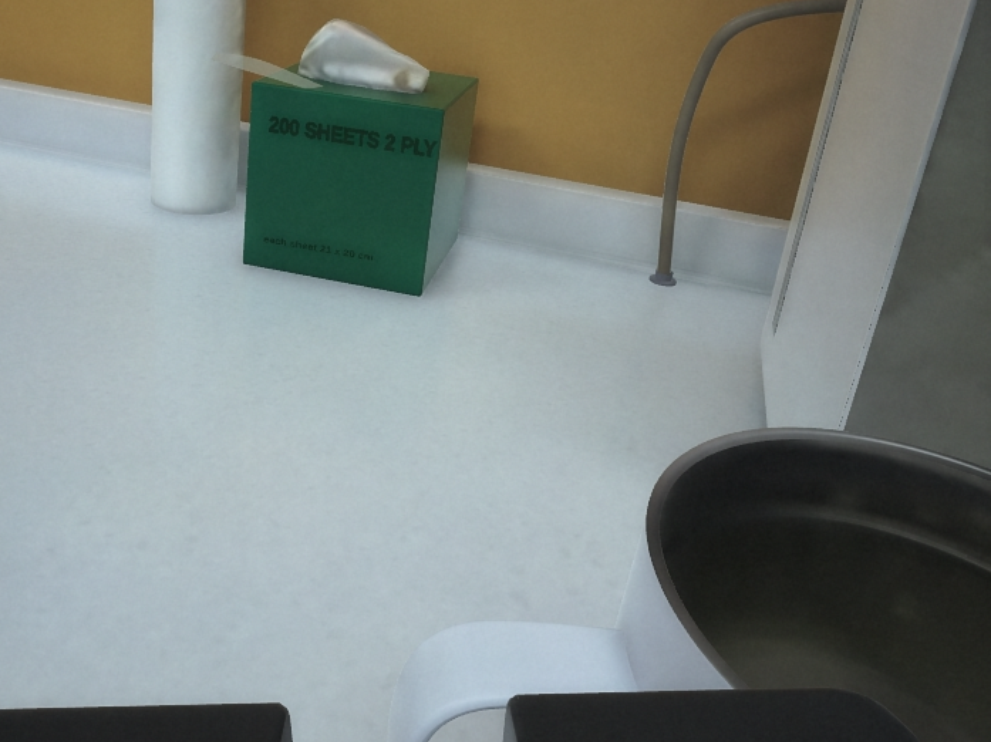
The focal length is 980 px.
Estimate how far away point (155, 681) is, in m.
0.298
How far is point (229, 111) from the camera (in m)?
0.669
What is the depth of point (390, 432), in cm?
44.6
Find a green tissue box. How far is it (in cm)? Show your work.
Pixel: (323, 132)
Endpoints: (317, 277), (352, 22)
Apparent size = √((352 - 317)² + (277 - 22)²) = 257 px
Actual size ≈ 15.5 cm
Distance from the camera = focal length · actual size / apparent size = 980 · 15.5 / 257 = 59.1 cm
